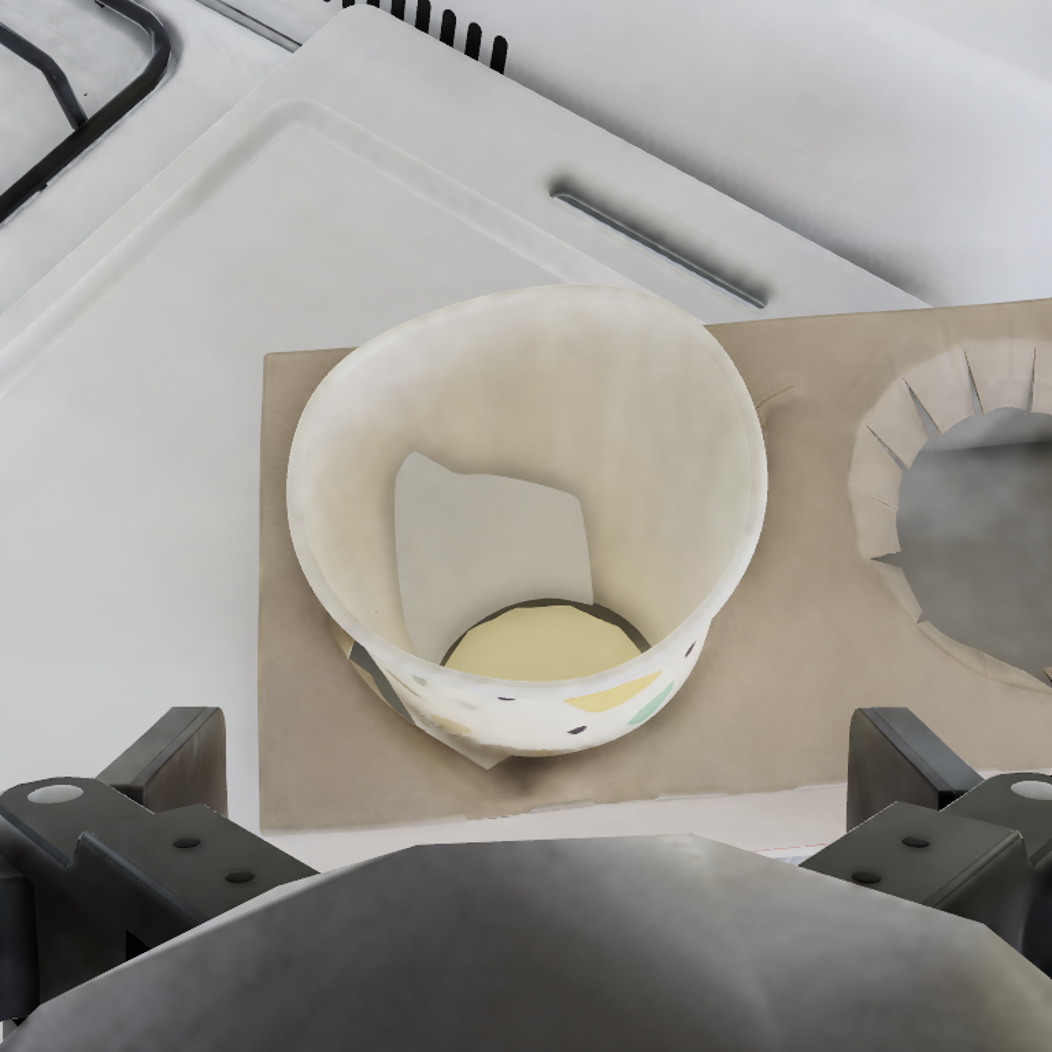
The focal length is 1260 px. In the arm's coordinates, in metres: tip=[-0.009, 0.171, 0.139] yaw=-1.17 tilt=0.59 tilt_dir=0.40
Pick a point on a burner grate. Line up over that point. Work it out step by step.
Burner grate: at (78, 140)
Spot straight below the gripper: (532, 903)
Gap right in the picture ≈ -0.167 m
Gap up in the picture ≈ 0.280 m
Picture right, in the arm's axes = (cos(yaw), sin(yaw)) = (cos(-1.17), sin(-1.17)) = (0.390, -0.921)
Picture up, in the arm's axes = (-sin(yaw), cos(yaw)) = (0.921, 0.390)
Move = gap right × picture right + gap up × picture up = -0.167 × (0.390, -0.921) + 0.280 × (0.921, 0.390) = (0.193, 0.263) m
Goal = tip + move = (-0.009, 0.171) + (0.193, 0.263) = (0.184, 0.434) m
Distance to move = √(0.193² + 0.263²) = 0.326 m
Lined up before the move (within 0.02 m)? 0.326 ≥ 0.02, so no
